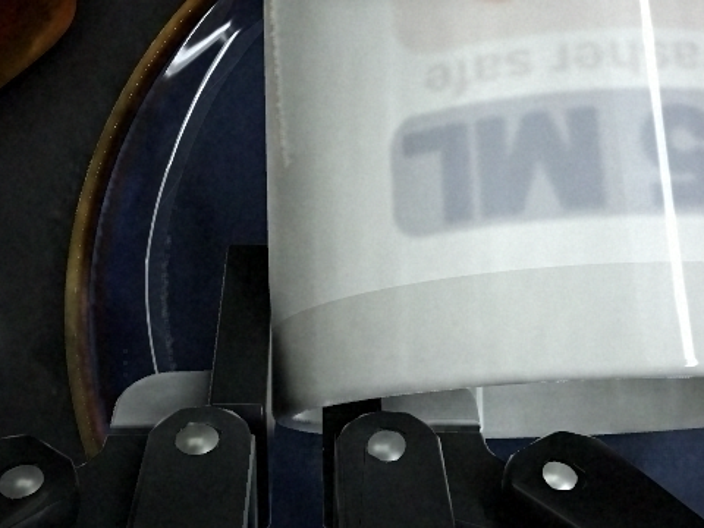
1. Tell me how far into the scene the spot at [125, 324] sits, measured from the camera. Report lengths in centimetres.
26.7 centimeters
2. How far does the camera sit from the spot at [690, 456], in centimetres?
24.7 centimeters
3. If you stretched a string from the spot at [341, 182] straight to the spot at [385, 446], how long would it be, in centimetres?
3.1 centimeters
4. Depth reading at the spot at [341, 182], in centimetres?
12.5 centimeters
5. The spot at [690, 456] to the spot at [71, 313], how far, in centimetres?
15.2 centimeters
6. Is it the spot at [445, 150] or the spot at [71, 313] that's closer to the camera?
The spot at [445, 150]
